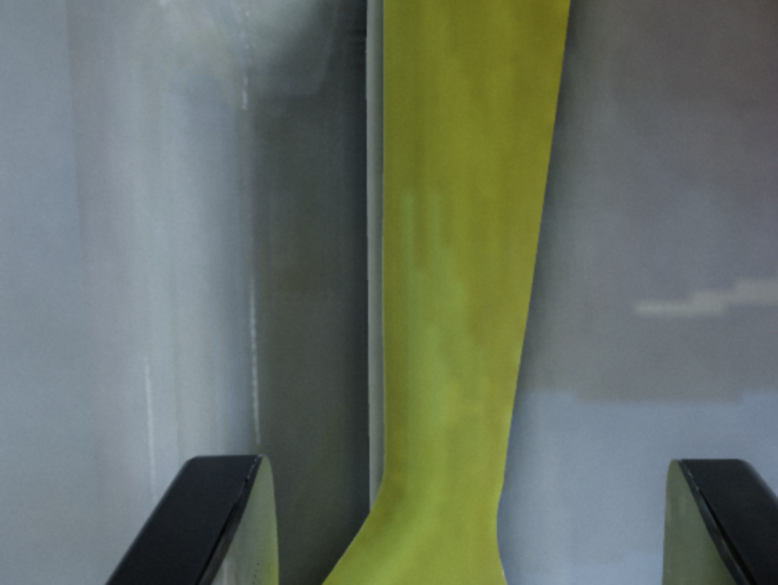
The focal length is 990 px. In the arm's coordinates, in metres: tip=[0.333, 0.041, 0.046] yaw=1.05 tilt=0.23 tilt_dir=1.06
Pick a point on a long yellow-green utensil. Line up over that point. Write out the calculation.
Long yellow-green utensil: pixel (457, 214)
Going straight down, the gripper lands at: (403, 431)
Gap right in the picture ≈ 0.006 m
Gap up in the picture ≈ 0.026 m
Picture right, in the arm's axes = (cos(yaw), sin(yaw)) = (cos(1.05), sin(1.05)) = (0.498, 0.867)
Picture up, in the arm's axes = (-sin(yaw), cos(yaw)) = (-0.867, 0.498)
Move = gap right × picture right + gap up × picture up = 0.006 × (0.498, 0.867) + 0.026 × (-0.867, 0.498) = (-0.020, 0.018) m
Target = tip + move = (0.333, 0.041) + (-0.020, 0.018) = (0.313, 0.059) m
Distance to move = √((-0.020)² + 0.018²) = 0.027 m
Lined up before moving (within 0.02 m)? 0.027 ≥ 0.02, so no
